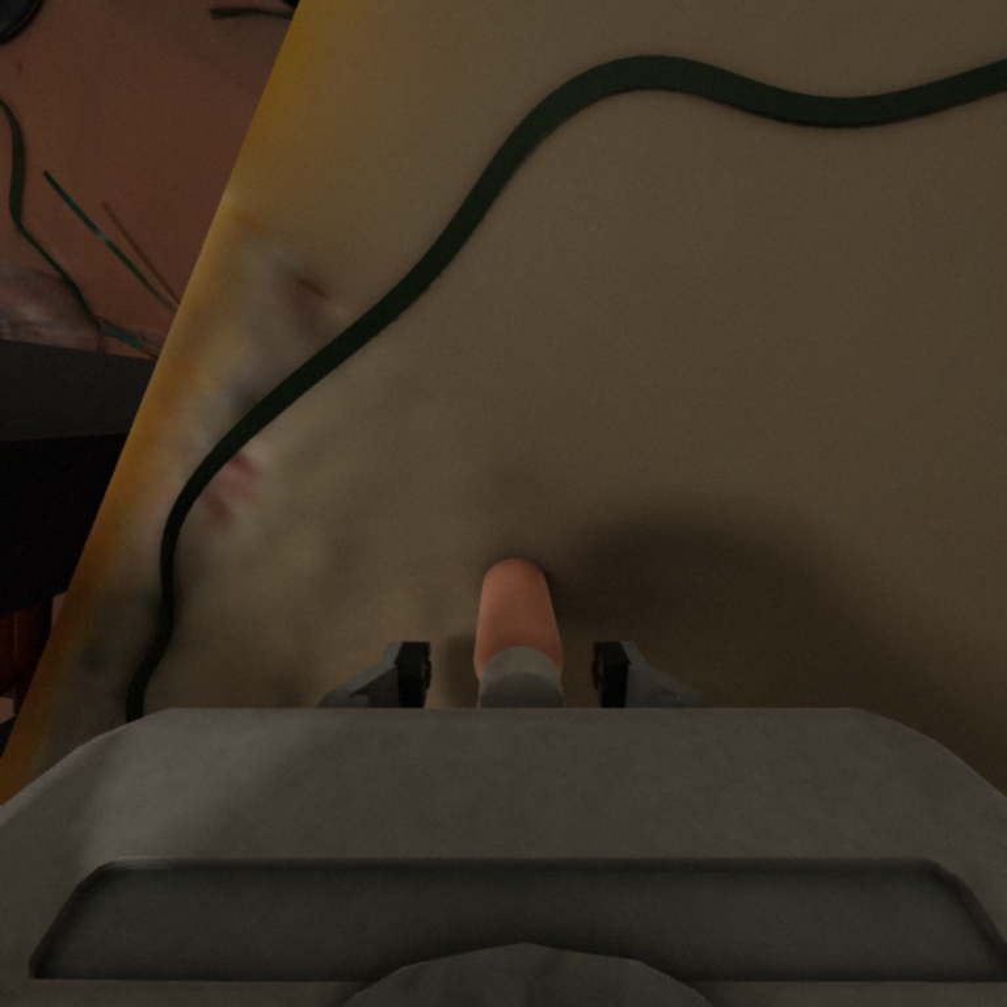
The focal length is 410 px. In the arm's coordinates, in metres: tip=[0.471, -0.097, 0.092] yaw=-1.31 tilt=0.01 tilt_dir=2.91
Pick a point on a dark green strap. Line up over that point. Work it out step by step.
Dark green strap: at (917, 98)
Spot straight below the gripper: (509, 589)
Offset right in the image ~ 0.165 m
Offset up in the image ~ 0.216 m
Image right, in the arm's axes = (cos(yaw), sin(yaw)) = (cos(-1.31), sin(-1.31)) = (0.258, -0.966)
Image up, in the arm's axes = (-sin(yaw), cos(yaw)) = (0.966, 0.258)
Move = offset right * image right + offset up * image up = 0.165 * (0.258, -0.966) + 0.216 * (0.966, 0.258) = (0.251, -0.104) m
New position = tip + move = (0.471, -0.097) + (0.251, -0.104) = (0.722, -0.201) m
Length of the move = sqrt(0.251**2 + (-0.104)**2) = 0.272 m
Lined up to begin with (within 0.02 m)? 0.272 >= 0.02, so no
